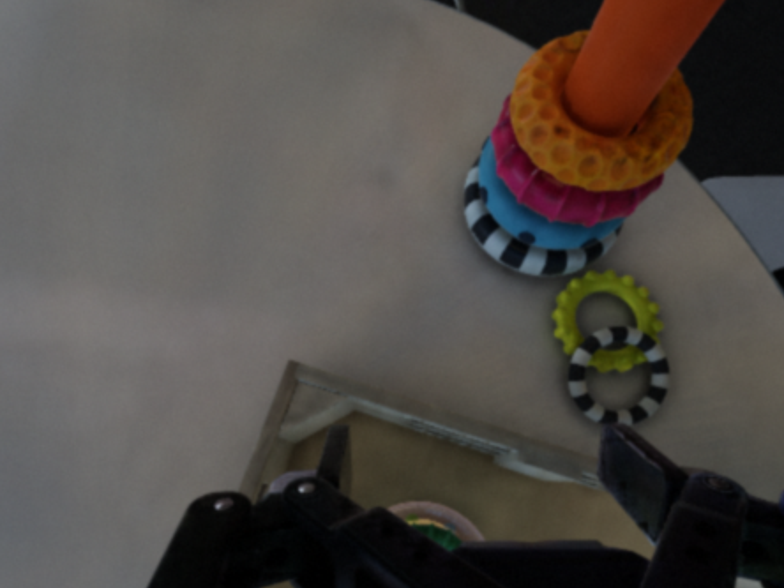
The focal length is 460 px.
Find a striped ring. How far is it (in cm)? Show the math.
Location: (657, 362)
Edge pixels: (569, 376), (668, 376)
Apparent span = 668 − 569 = 99 px
Physical span ≈ 5.9 cm
Depth = focal length × physical span / apparent span = 460 × 5.9 / 99 = 27.4 cm
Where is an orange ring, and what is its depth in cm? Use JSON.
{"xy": [550, 64], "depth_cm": 22.1}
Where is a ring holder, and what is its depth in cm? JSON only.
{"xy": [648, 27], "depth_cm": 16.9}
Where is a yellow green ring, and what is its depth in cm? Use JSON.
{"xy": [592, 281], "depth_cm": 29.3}
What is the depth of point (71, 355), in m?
0.29
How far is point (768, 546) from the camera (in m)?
0.10
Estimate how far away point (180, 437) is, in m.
0.28
